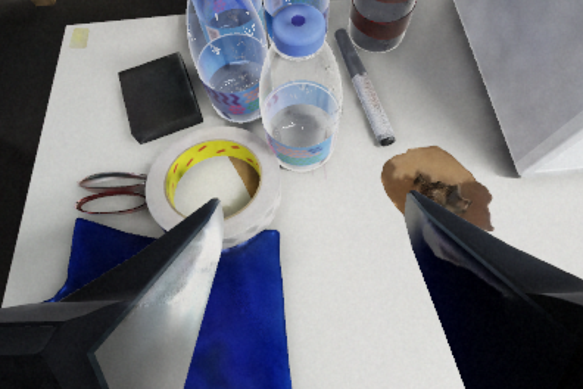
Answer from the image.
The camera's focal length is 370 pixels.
What's the minimum gripper opening that fits around the flat black block at pixel (149, 96) in cm? Number only.
6.7

Between the water bottle at pixel (212, 18) and the white patterned tape roll at pixel (159, 189), which is further from where the shot was taken?
white patterned tape roll

